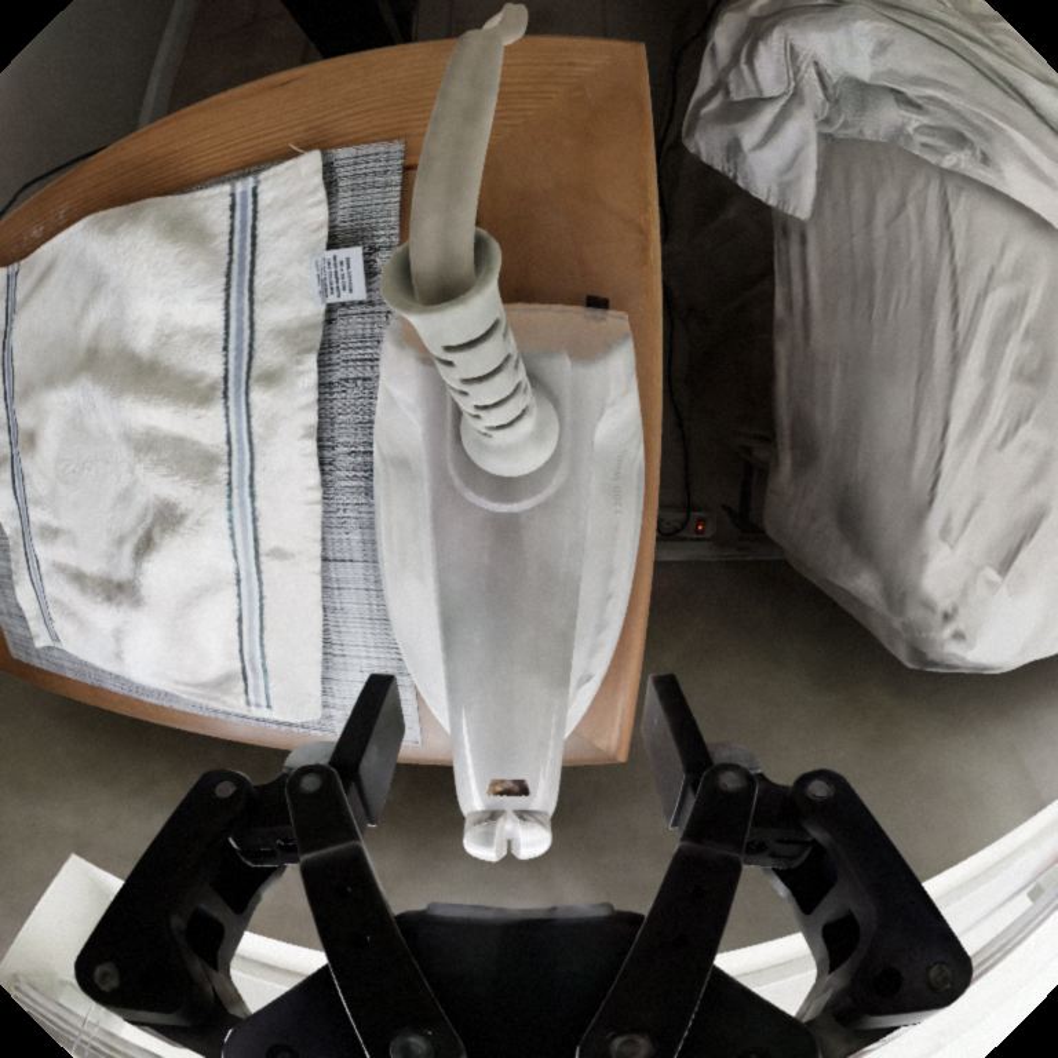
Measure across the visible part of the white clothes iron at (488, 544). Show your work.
Physical size ≈ 11.0 cm
Opposite edges: (377, 544), (638, 544)
Size in pixels = 638 − 377 = 261 px
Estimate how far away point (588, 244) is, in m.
0.185
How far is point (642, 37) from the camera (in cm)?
56.5
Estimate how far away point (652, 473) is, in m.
0.220
